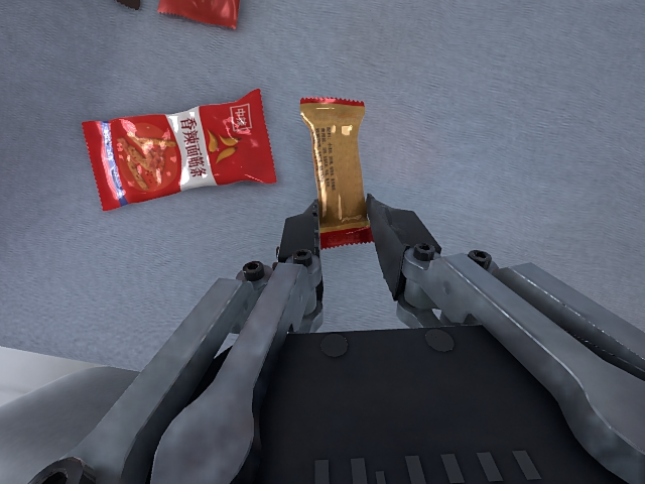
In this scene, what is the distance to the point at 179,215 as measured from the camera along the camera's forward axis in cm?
18.6

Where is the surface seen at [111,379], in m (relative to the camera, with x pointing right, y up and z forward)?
(-0.323, -0.210, 0.395)

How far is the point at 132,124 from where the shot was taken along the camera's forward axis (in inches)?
6.92

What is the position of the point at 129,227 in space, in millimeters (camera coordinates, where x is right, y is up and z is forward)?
(-139, 11, 186)

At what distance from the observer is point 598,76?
0.183m

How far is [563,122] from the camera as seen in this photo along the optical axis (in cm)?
18.4

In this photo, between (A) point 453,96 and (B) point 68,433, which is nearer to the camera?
(A) point 453,96

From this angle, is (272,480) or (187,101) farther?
(187,101)

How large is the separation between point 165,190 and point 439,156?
0.196 metres

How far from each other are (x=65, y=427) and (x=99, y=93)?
372 millimetres

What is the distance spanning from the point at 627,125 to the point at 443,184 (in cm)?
13.7

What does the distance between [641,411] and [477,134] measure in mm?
195

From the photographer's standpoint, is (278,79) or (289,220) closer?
(289,220)

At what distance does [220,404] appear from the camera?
0.034 meters

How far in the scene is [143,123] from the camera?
0.576ft

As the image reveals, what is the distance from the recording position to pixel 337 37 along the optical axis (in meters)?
0.184

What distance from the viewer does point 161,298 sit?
0.616ft
